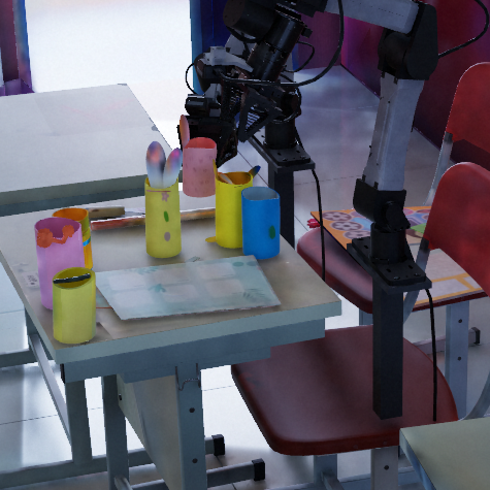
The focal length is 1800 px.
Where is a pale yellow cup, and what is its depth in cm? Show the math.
Position in the image: (156, 214)
Edge pixels: (164, 151), (164, 257)
Apparent span = 257 - 151 = 106 px
Actual span: about 19.2 cm
Distance = focal length * actual span / apparent span = 1800 * 19.2 / 106 = 326.0 cm
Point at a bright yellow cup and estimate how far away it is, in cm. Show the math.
Position in the image: (227, 236)
Edge pixels: (225, 247), (235, 171)
Apparent span = sqrt((235 - 225)^2 + (247 - 171)^2) = 77 px
Actual span: about 13.9 cm
Distance = focal length * actual span / apparent span = 1800 * 13.9 / 77 = 324.9 cm
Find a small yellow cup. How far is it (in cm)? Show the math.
Position in the image: (75, 317)
Edge pixels: (74, 267), (74, 343)
Apparent span = 343 - 267 = 76 px
Actual span: about 12.4 cm
Distance = focal length * actual span / apparent span = 1800 * 12.4 / 76 = 293.7 cm
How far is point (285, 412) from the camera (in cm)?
334.1
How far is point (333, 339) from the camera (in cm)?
360.7
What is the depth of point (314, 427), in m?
3.276
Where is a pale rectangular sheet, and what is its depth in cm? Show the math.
Position in the image: (236, 286)
Edge pixels: (103, 295), (268, 279)
Apparent span = sqrt((268 - 103)^2 + (295 - 279)^2) = 166 px
Actual span: about 28.4 cm
Distance = focal length * actual span / apparent span = 1800 * 28.4 / 166 = 308.0 cm
